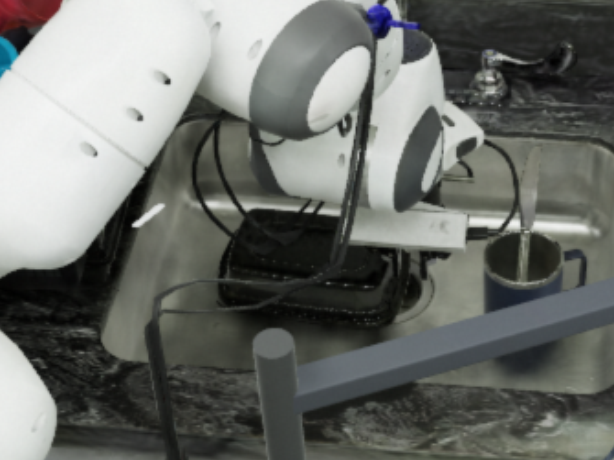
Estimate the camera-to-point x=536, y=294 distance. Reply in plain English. The depth is 1.56 m.
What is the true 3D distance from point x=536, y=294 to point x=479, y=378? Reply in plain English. approx 0.11 m
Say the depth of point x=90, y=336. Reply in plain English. Maybe 1.47 m.
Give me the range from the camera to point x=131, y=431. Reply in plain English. The camera is 1.38 m from point x=131, y=431.
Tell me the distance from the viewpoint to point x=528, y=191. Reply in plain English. Around 1.60 m.
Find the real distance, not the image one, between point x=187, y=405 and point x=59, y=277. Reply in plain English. Close to 0.18 m.
